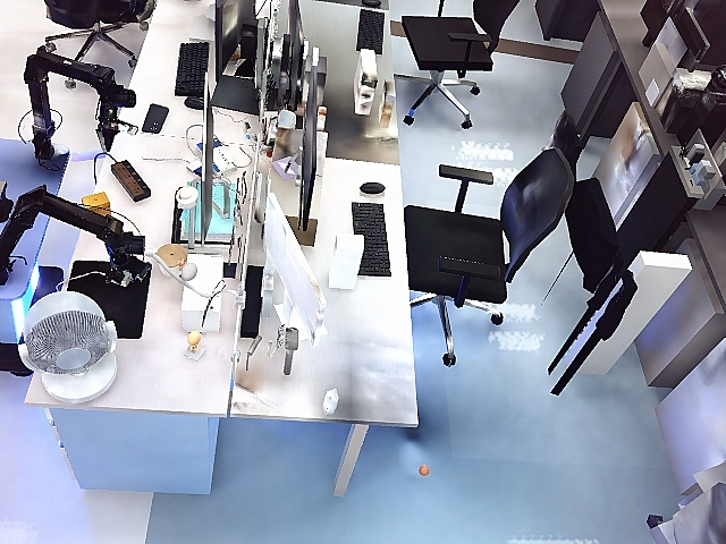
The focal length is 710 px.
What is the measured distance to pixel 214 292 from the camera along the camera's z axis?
2217mm

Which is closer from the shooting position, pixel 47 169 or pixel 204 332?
pixel 204 332

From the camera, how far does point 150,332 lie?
230.5 cm

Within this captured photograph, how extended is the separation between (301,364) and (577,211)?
4.911 ft

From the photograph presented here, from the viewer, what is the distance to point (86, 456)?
8.107ft

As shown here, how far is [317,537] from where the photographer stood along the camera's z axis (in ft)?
8.932

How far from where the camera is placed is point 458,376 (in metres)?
3.277

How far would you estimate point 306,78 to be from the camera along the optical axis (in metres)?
3.002

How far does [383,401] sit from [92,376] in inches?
35.25

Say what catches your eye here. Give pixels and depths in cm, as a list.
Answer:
- black monitor (207,214): 227.5 cm
- black keyboard (188,69): 312.3 cm
- fan (66,371): 202.3 cm

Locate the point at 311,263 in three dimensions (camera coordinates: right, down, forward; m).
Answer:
(-0.188, -0.031, 2.589)

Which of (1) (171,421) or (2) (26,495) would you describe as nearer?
(1) (171,421)

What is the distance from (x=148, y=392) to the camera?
85.55 inches

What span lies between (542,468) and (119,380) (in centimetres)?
182.2

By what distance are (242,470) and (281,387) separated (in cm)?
75.9

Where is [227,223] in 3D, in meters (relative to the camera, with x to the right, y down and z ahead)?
(-0.480, -0.171, 2.519)

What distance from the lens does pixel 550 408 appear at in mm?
3248

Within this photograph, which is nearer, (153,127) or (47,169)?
(47,169)
